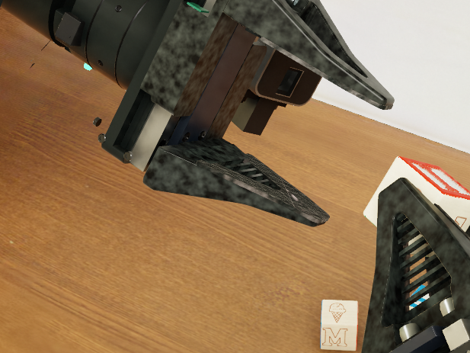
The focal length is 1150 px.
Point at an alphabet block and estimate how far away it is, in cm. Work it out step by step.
Position in the image: (339, 335)
Endpoints: (338, 349), (340, 300)
Span in pixels = √((340 − 338)² + (349 − 300)²) = 49 px
Actual span ≈ 4.1 cm
Distance = focal length × actual span / span in pixels = 1150 × 4.1 / 49 = 96.2 cm
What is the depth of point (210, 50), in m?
0.498
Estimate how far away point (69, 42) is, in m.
0.523
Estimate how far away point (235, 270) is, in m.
1.036
